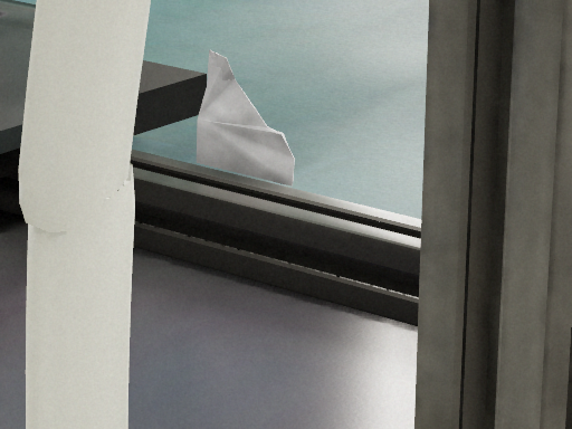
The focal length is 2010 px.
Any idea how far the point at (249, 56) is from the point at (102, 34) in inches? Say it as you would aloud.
Twenty inches.
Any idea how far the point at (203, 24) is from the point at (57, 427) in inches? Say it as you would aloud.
Twenty-two inches.
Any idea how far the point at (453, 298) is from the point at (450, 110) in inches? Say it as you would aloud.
One inch.
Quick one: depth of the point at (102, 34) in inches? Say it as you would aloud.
Eight inches.
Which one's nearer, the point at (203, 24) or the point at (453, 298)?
The point at (453, 298).
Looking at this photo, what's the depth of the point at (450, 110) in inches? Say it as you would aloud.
Ten inches.
